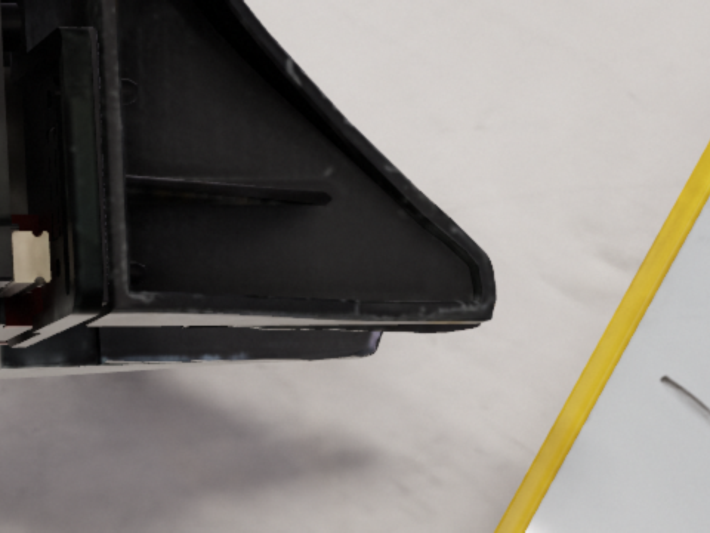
Query: Let me know the depth of the spot at [595, 208]. In centimetres, please.
Result: As far as I can tell, the spot at [595, 208] is 75.3 cm from the camera.
Query: Let me know the depth of the spot at [574, 316]. In centimetres, please.
Result: As far as I can tell, the spot at [574, 316] is 72.5 cm from the camera.
Query: Let me know the depth of the spot at [169, 502]. In centimetres, please.
Result: As far as I can tell, the spot at [169, 502] is 68.3 cm from the camera.
Query: Let me know the depth of the spot at [264, 163]. In centimetres, please.
Result: As far as I can tell, the spot at [264, 163] is 60.5 cm from the camera.
Query: Let me know the depth of the spot at [308, 228]. In centimetres, please.
Result: As far as I can tell, the spot at [308, 228] is 60.7 cm from the camera.
Query: Let me know the depth of the spot at [406, 301]. In centimetres, please.
Result: As far as I can tell, the spot at [406, 301] is 60.9 cm from the camera.
